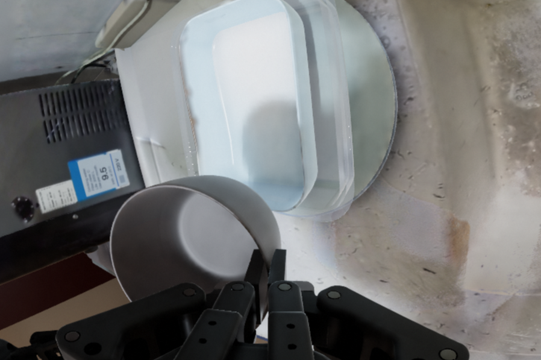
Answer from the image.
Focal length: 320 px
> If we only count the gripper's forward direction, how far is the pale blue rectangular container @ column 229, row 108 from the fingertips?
20.2 cm
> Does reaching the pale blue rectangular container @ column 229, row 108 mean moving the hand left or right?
left
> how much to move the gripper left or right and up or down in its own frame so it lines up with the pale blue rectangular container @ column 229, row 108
left: 6.2 cm, up: 8.6 cm
